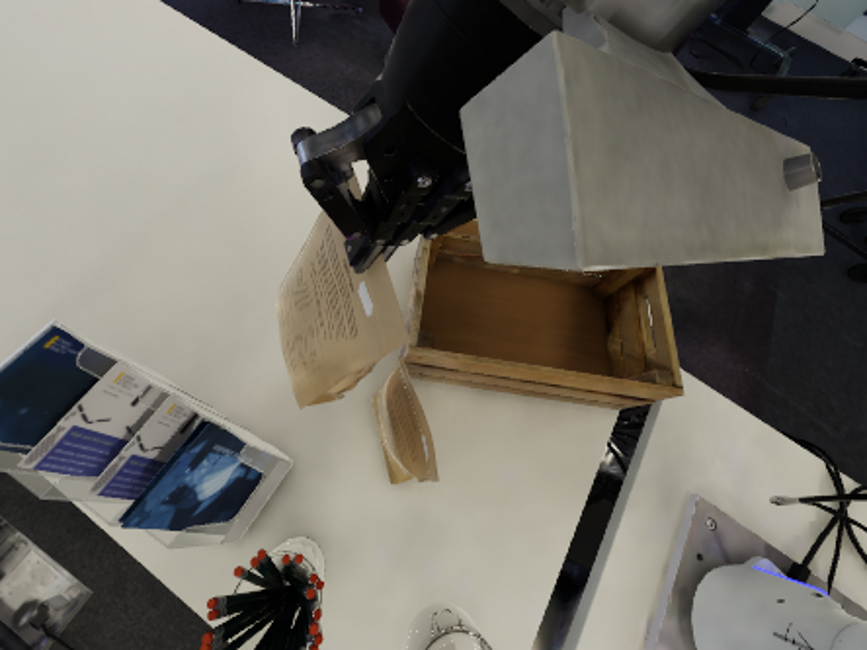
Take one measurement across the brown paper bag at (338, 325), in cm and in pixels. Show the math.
Real span ≈ 12.8 cm
Opposite edges: (309, 234), (357, 383)
Apparent span = √((357 - 309)² + (383 - 234)²) = 157 px
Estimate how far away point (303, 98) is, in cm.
79.8
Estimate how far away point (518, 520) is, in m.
0.518
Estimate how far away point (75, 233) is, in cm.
61.0
